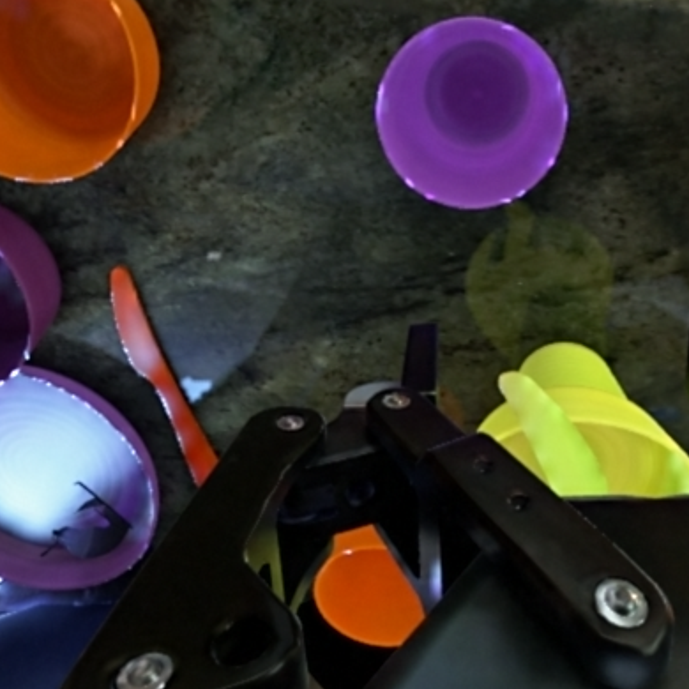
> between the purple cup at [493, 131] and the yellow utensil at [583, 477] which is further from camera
The purple cup.
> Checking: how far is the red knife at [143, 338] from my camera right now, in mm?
Approx. 430 millimetres.
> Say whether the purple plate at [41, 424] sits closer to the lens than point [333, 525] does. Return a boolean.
False
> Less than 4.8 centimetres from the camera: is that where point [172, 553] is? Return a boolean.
False
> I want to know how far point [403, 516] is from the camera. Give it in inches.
Approx. 4.9 inches.
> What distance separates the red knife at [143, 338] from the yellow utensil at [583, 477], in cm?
Approx. 28.9 centimetres.
